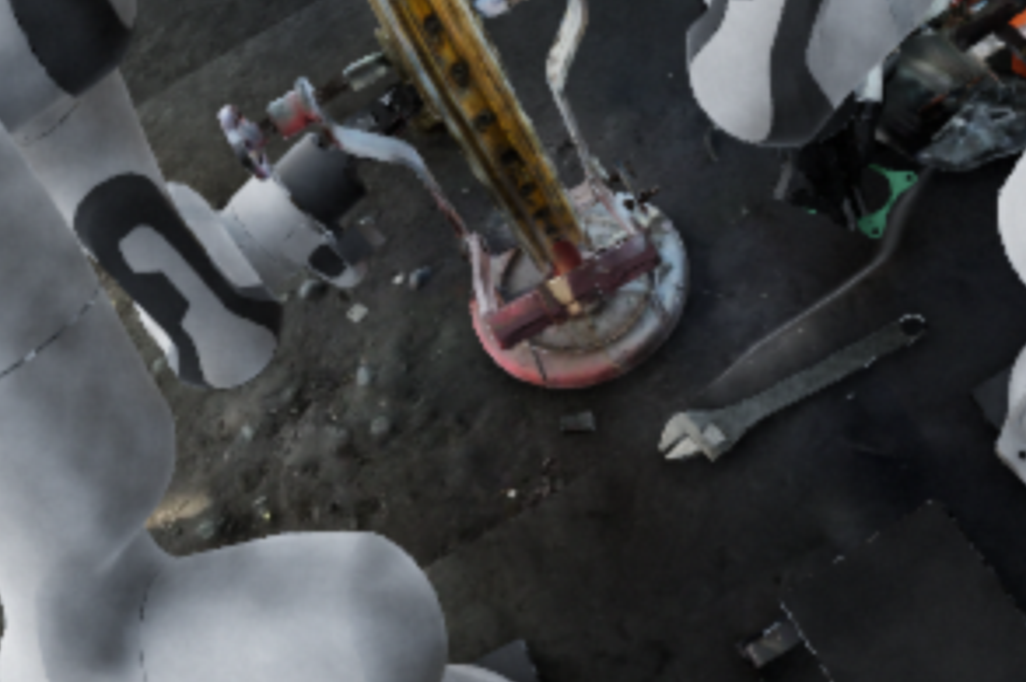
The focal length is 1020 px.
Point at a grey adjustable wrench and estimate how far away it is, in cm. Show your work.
Position in the image: (761, 407)
Edges: (662, 454), (903, 349)
Size in the image = √((903 - 662)² + (454 - 349)²) = 263 px
Real size ≈ 21.9 cm
Depth = focal length · real size / size in the image = 1020 · 21.9 / 263 = 84.9 cm
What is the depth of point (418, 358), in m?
1.006
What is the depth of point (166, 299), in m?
0.630
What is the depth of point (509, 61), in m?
1.214
